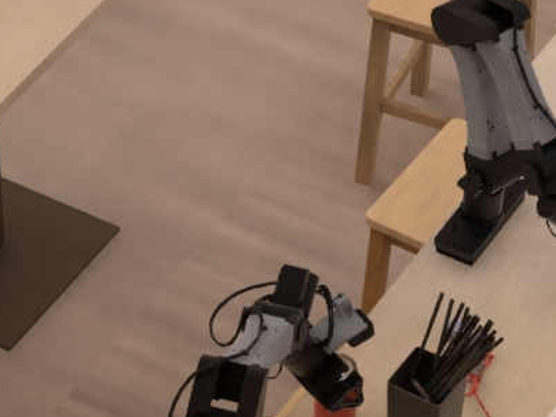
Could you estimate how far the spot at pixel x=164, y=219 is from the camera? Answer: 5.73 m
Which of the spot at pixel x=141, y=313 or the spot at pixel x=515, y=198 is the shorter distance from the camera? Answer: the spot at pixel x=515, y=198
Please tell me the depth of the spot at pixel x=179, y=311 as seen from the camera. Answer: 5.55 m
So how far away from us is the spot at pixel x=435, y=357 in this picture? Answer: 4.26 m
the spot at pixel x=518, y=131 or the spot at pixel x=193, y=248 nearer to camera Answer: the spot at pixel x=518, y=131
Determine the distance from the spot at pixel x=435, y=357 to the spot at pixel x=518, y=131. Answer: 0.38 m
How far apart, point to point, are the spot at pixel x=141, y=313 and the spot at pixel x=164, y=219? Answer: 0.26 m
